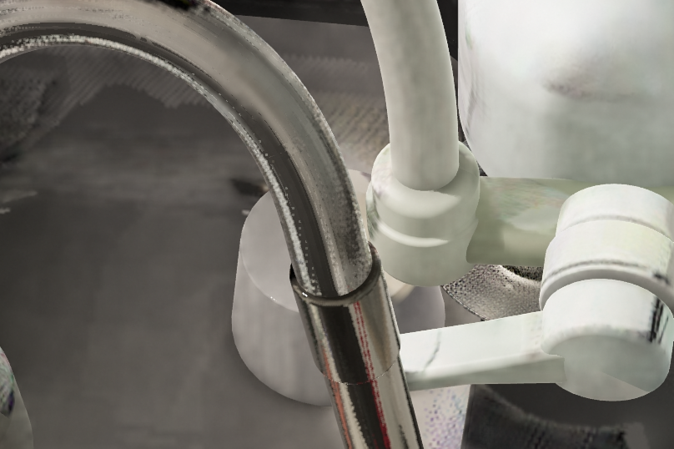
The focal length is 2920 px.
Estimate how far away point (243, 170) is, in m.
1.150
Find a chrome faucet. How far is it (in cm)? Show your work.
Pixel: (361, 315)
Edge pixels: (316, 364), (401, 342)
Apparent size = √((401 - 316)² + (364 - 342)²) = 88 px
True size ≈ 1.8 cm
Depth = focal length · true size / apparent size = 2920 · 1.8 / 88 = 59.7 cm
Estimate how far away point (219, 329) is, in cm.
111.6
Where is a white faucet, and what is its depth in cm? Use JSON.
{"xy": [613, 329], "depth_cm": 78.0}
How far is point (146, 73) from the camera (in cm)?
112.4
